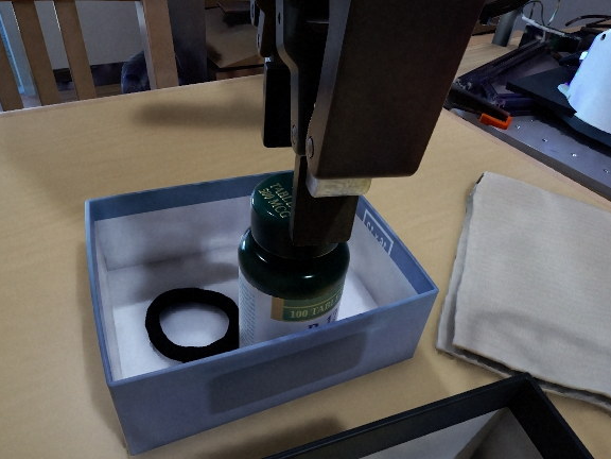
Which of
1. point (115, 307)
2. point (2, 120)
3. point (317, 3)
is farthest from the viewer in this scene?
point (2, 120)

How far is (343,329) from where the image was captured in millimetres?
212

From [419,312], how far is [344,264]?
0.060 meters

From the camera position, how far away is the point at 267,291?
0.192 metres

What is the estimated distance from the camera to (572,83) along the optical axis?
23.27 inches

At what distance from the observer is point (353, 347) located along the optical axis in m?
0.227

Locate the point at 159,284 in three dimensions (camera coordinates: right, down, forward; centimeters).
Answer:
(-9.0, 3.4, 28.8)

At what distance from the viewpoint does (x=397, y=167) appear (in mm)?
113

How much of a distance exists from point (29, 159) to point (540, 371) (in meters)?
0.405

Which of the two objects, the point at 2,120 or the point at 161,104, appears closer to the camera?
the point at 2,120

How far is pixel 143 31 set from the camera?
0.637 metres

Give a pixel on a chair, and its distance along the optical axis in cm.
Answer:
(38,64), 60.8 cm

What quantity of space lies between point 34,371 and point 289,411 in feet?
0.432

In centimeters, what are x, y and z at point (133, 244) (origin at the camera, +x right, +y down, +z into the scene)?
(-10.7, 1.0, 28.9)

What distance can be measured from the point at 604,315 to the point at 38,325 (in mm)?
344

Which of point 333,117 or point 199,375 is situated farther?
point 199,375

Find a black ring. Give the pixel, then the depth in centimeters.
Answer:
(222,346), 24.7 centimeters

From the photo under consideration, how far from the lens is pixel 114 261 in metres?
0.291

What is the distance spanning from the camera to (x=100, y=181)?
1.216 ft
